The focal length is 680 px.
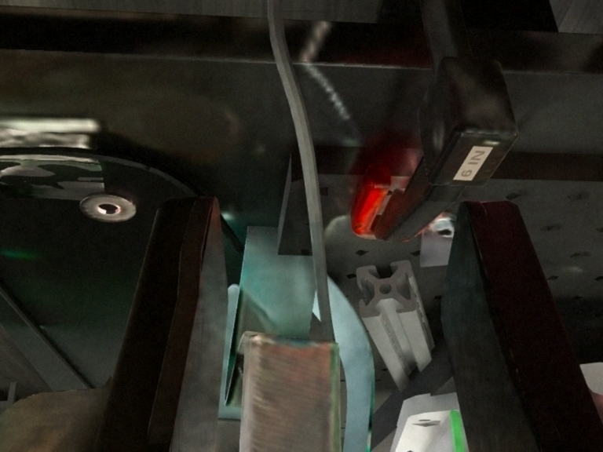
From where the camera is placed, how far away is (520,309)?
6.7cm

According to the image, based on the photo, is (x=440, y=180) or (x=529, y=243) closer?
(x=529, y=243)

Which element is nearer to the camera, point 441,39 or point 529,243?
point 529,243

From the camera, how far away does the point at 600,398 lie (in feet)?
0.205

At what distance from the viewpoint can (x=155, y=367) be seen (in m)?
0.061

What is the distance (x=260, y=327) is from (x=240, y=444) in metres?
0.089

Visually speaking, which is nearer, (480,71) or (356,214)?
(480,71)

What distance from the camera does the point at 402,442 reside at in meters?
0.427

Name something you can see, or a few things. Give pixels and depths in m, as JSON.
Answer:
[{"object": "washer", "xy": [118, 200], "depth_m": 0.278}]

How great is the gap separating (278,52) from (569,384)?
0.168 meters

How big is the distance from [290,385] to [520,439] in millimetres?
168

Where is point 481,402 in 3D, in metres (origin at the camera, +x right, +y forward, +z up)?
(0.019, 0.073, -0.019)

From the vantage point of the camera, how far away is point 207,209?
7.8 centimetres

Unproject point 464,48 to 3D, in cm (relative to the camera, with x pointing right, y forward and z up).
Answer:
(4.7, 19.8, 5.2)

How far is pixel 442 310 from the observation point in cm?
9.3

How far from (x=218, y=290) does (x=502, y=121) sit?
121 mm

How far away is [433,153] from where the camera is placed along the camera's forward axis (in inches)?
7.64

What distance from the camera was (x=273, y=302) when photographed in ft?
0.992
